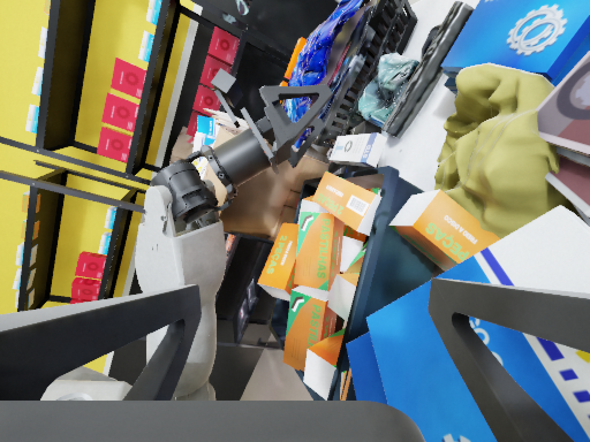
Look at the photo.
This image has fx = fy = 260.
closest to lens, the point at (460, 328) or the black plastic basket at (409, 28):
point at (460, 328)
estimated depth of the small white box at (364, 152) (centimeters):
42.6
the orange white box at (319, 379) distance from lens (centimeters):
29.2
estimated depth of the point at (471, 342) (centimeters):
8.0
proximity winner the point at (67, 15) vs the point at (354, 31):
point at (354, 31)
farthest of the point at (82, 372) and the point at (316, 336):
point at (82, 372)
